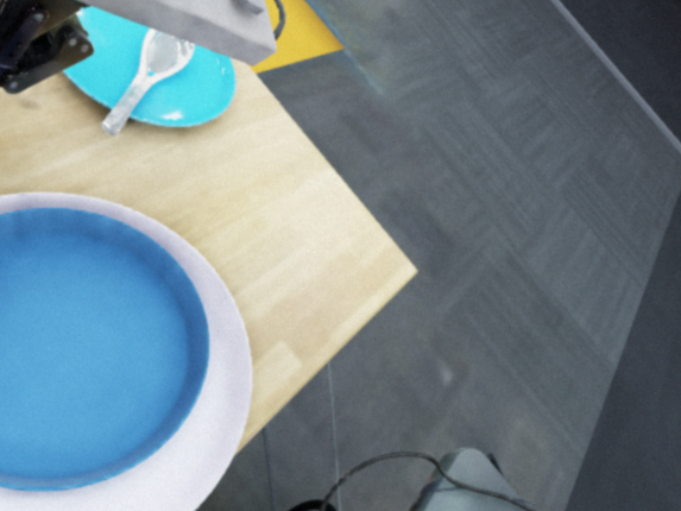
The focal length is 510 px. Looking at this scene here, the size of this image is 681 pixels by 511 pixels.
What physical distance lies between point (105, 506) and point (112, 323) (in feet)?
0.39

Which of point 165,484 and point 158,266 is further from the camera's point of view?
point 158,266

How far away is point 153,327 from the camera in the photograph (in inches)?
14.24

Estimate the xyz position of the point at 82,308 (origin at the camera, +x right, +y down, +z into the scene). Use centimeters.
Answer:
(-18.1, 3.7, 34.0)

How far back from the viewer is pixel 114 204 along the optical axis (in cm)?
37.3

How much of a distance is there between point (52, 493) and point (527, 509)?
348 millimetres

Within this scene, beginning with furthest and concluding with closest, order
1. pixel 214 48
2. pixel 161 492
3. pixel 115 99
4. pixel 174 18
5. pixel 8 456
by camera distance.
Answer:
pixel 115 99
pixel 161 492
pixel 8 456
pixel 214 48
pixel 174 18

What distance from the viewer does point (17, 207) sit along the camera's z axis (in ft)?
1.11

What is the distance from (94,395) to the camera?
0.32m

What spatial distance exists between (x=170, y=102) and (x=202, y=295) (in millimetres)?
195

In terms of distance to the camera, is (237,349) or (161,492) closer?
(161,492)

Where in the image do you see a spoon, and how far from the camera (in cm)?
(163, 60), 48.0 cm

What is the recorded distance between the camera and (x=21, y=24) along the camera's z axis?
254 mm

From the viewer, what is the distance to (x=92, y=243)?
0.36 metres

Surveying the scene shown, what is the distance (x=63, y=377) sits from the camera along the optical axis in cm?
31.3

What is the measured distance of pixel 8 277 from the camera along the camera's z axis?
32.2 centimetres

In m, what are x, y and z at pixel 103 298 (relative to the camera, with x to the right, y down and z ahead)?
(-0.171, 0.032, 0.351)

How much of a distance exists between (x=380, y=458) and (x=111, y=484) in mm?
189
